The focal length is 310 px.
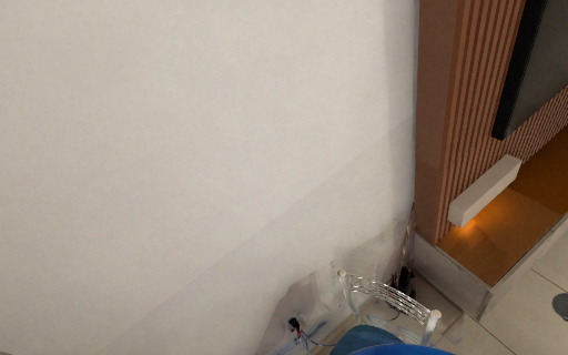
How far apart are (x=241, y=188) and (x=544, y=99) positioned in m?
1.149

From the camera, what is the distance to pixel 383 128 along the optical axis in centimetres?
104.8

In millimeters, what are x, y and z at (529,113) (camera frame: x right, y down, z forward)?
(890, -231, 1131)

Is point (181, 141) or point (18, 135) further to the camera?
point (181, 141)

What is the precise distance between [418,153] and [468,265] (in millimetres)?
592

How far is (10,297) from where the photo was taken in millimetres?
632

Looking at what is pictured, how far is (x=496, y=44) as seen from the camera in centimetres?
85.1

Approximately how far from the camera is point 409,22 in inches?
34.04

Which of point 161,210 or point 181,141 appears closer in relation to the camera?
point 181,141

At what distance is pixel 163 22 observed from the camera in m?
0.535

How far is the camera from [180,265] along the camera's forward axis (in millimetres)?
849

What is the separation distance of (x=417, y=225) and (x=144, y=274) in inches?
46.83

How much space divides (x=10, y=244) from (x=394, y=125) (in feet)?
3.487

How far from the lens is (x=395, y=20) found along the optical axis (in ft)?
2.725

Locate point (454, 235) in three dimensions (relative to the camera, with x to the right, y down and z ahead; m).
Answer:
(0.787, 0.269, 1.444)

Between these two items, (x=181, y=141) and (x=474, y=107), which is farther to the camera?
(x=474, y=107)

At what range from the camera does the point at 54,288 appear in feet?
2.219
